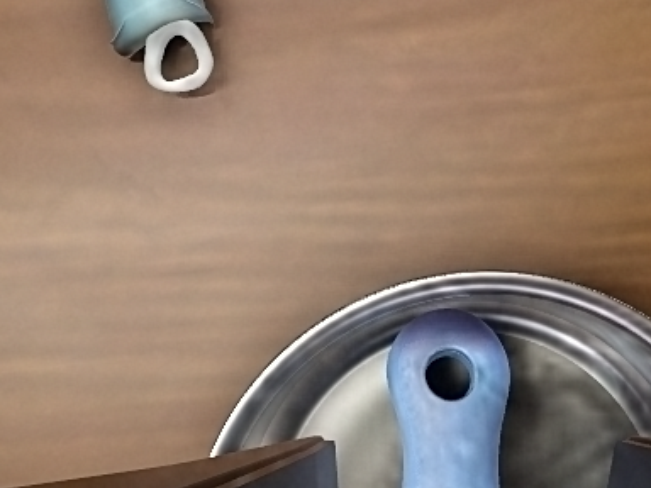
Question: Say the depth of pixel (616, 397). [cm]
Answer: 15.8 cm

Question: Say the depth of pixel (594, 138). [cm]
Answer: 16.3 cm

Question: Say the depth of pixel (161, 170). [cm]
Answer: 17.2 cm

